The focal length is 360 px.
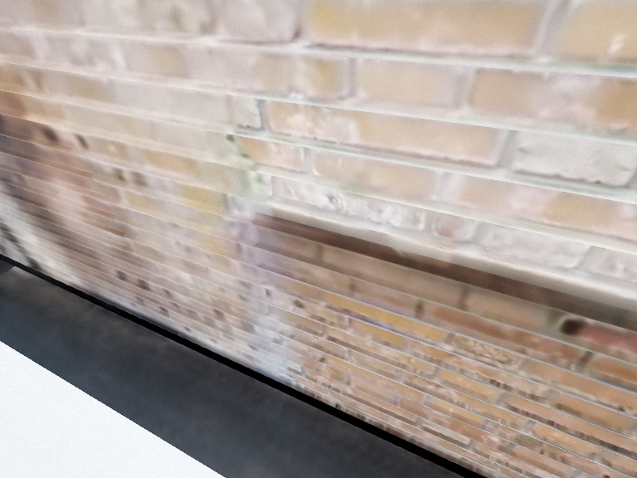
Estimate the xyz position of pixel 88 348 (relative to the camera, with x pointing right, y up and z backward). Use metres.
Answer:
(-0.825, -0.394, -1.296)

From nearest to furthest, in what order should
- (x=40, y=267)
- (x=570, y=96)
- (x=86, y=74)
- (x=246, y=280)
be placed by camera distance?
(x=570, y=96)
(x=86, y=74)
(x=246, y=280)
(x=40, y=267)

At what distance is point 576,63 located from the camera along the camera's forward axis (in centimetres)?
32.0

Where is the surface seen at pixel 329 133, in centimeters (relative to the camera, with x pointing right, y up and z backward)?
(1.5, 14.1, -48.4)

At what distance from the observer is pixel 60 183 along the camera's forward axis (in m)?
0.920

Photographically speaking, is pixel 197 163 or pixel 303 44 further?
pixel 197 163

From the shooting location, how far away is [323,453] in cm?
100.6

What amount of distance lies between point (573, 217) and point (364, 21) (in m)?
0.318

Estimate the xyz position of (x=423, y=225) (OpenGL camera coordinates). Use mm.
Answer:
(149, 19, -512)

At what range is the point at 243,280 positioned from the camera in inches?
31.90

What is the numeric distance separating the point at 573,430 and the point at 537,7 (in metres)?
0.688

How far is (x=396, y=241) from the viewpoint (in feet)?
1.813

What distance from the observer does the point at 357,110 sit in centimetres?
44.7

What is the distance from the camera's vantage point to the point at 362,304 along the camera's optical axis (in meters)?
0.686

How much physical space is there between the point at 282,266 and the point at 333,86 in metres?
0.384

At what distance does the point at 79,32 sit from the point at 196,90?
219 mm

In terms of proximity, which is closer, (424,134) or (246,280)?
(424,134)

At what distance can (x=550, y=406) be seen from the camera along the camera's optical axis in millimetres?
621

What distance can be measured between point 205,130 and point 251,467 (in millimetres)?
897

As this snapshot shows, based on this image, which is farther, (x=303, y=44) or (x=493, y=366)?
(x=493, y=366)

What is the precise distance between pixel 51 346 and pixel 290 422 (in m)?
0.933

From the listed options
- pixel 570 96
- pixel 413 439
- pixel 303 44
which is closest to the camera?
pixel 570 96

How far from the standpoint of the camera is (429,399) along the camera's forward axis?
796 millimetres
